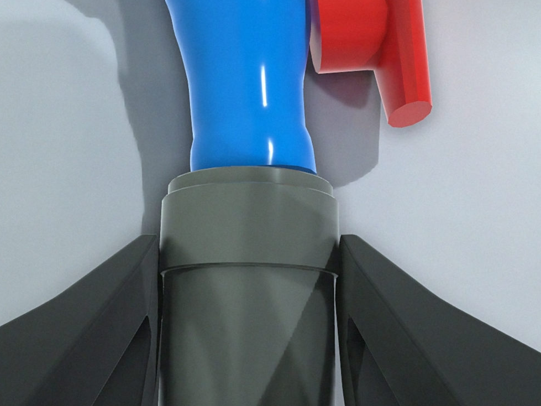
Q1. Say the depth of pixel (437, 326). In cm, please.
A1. About 7.0 centimeters

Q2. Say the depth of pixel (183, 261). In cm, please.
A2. About 10.3 centimeters

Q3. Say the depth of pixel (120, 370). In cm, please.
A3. About 9.9 centimeters

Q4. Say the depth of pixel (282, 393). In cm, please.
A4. About 9.7 centimeters

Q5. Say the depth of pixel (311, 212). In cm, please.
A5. About 10.6 centimeters

